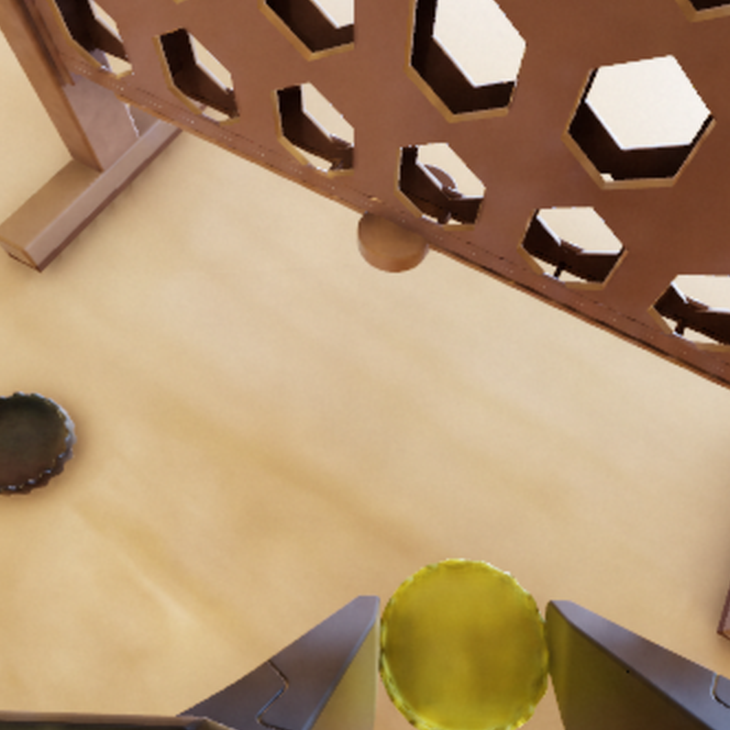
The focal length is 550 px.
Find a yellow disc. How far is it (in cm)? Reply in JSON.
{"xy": [454, 647], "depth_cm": 10.2}
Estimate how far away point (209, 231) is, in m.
0.205
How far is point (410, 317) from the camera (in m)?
0.197
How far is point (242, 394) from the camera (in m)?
0.181
